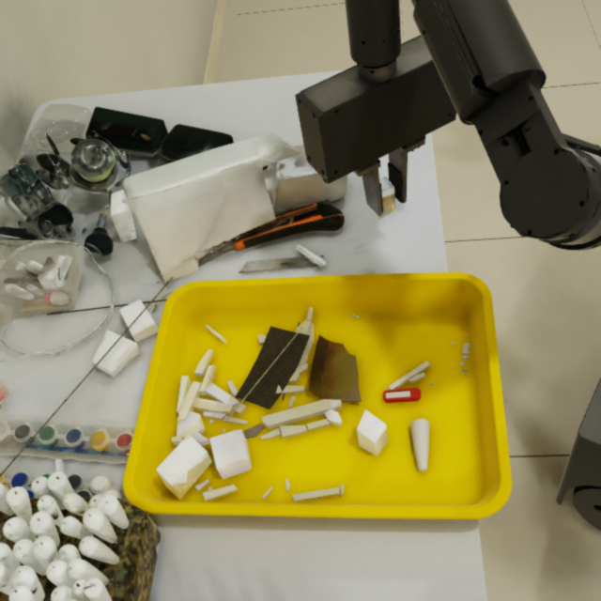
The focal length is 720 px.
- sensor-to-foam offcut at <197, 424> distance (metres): 0.745
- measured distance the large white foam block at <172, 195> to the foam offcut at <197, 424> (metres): 0.289
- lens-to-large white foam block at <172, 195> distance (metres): 0.873
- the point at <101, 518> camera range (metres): 0.586
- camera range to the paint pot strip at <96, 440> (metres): 0.737
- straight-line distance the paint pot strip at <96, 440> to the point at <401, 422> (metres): 0.310
